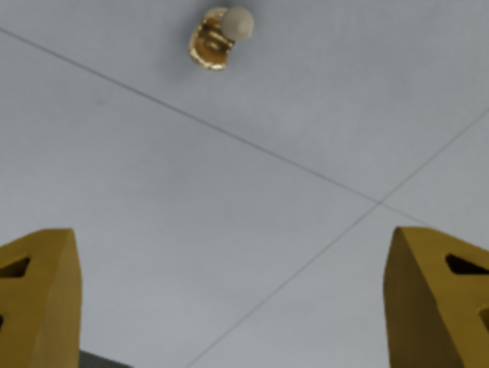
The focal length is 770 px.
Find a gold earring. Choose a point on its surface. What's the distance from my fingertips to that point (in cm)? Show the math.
Where the fingertips would meet: pixel (234, 244), depth ≈ 10.9 cm
Gold earring: pixel (225, 28), depth ≈ 15.2 cm
Ahead = object depth − fingertip depth = 15.2 − 10.9 = 4.3 cm
Right of the fingertips ≈ 0.0 cm
Down from the fingertips ≈ -3.7 cm
Distance = √(ahead² + right² + down²) = √(4.3² + 0.0² + (-3.7)²) = 5.7 cm
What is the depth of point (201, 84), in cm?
17.4
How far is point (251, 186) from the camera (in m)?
0.197
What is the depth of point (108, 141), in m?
0.186
